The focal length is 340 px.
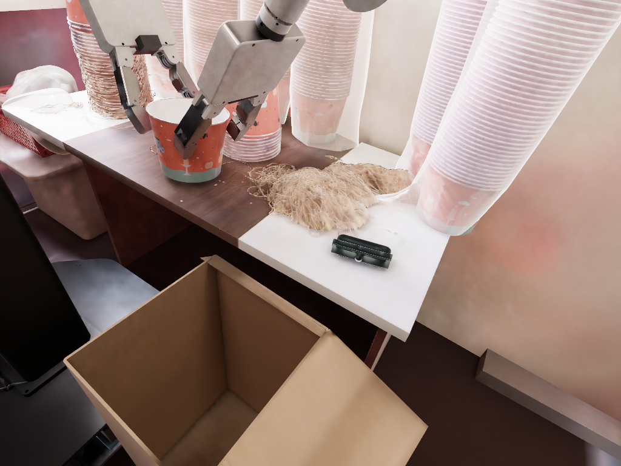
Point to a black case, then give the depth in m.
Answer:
(358,250), 0.622 m

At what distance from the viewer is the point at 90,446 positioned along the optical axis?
0.759m

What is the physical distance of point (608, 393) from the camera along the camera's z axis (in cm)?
100.0

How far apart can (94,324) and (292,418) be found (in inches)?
25.62

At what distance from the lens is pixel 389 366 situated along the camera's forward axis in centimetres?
114.3

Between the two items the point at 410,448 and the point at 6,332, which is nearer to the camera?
the point at 410,448

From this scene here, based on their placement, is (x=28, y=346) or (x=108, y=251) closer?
(x=28, y=346)

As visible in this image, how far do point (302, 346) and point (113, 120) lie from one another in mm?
818

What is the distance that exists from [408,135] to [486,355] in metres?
0.786

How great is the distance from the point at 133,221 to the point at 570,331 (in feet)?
4.873

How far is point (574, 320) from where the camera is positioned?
3.119 ft

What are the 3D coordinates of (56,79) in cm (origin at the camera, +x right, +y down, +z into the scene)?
(-76.7, -46.3, 102.3)

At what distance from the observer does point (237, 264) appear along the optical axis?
141.4cm

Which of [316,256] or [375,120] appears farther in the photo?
[375,120]

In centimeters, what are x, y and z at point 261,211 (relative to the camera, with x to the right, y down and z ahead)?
(-10.3, -4.5, 71.2)

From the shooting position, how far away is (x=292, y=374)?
498 mm

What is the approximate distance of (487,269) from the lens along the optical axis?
3.357 ft

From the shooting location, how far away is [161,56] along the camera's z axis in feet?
2.496
